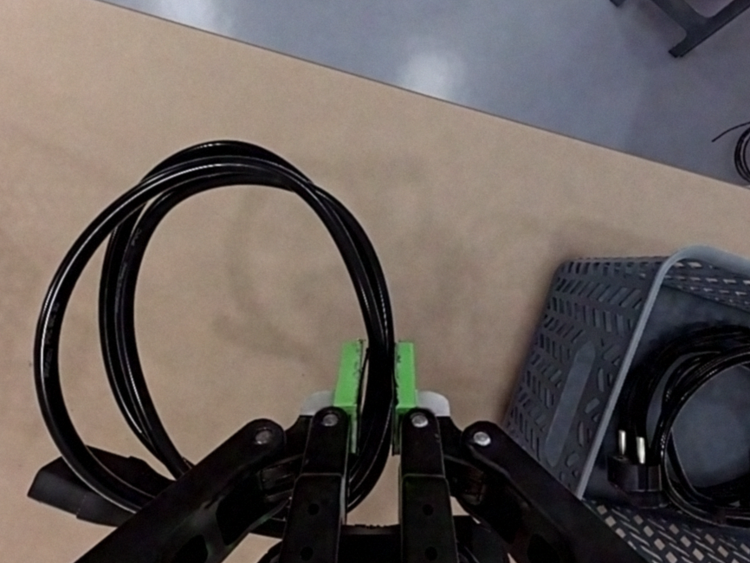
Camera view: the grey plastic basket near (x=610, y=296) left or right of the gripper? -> Right
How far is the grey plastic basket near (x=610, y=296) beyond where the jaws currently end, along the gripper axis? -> 6.9 cm
